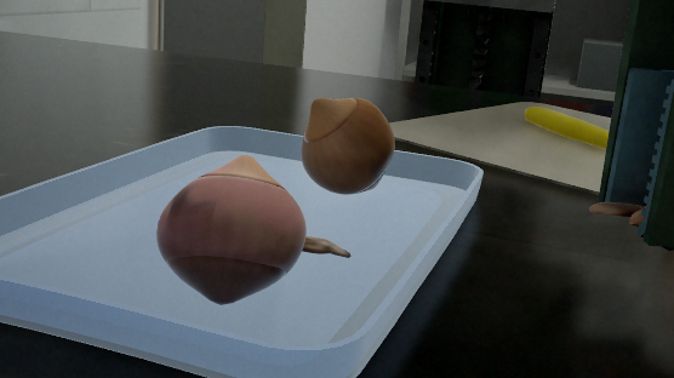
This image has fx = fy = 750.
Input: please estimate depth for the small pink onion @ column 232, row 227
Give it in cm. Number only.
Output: 18.1
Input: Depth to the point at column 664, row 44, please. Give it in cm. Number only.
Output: 22.9
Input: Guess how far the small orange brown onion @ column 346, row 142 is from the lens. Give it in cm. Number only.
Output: 27.9
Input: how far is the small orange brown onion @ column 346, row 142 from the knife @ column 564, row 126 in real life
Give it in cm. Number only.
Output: 22.4
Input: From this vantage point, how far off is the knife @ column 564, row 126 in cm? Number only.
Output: 45.6
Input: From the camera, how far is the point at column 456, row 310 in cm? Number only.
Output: 21.5
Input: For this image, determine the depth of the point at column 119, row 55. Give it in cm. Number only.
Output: 67.3
